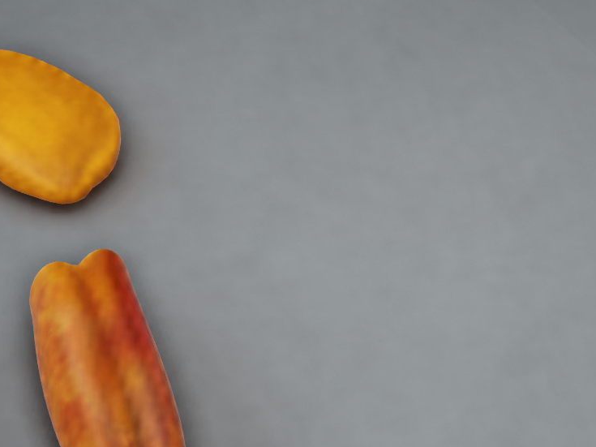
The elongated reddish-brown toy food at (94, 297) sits 53 cm from the camera.
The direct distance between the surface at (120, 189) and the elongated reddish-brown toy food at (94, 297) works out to 6 cm.
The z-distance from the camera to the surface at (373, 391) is 55 cm.
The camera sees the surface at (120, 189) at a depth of 59 cm.
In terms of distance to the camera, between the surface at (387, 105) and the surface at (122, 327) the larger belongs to the surface at (387, 105).
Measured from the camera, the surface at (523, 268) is 58 cm away.
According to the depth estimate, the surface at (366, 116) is 61 cm from the camera.
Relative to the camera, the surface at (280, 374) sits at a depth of 55 cm.
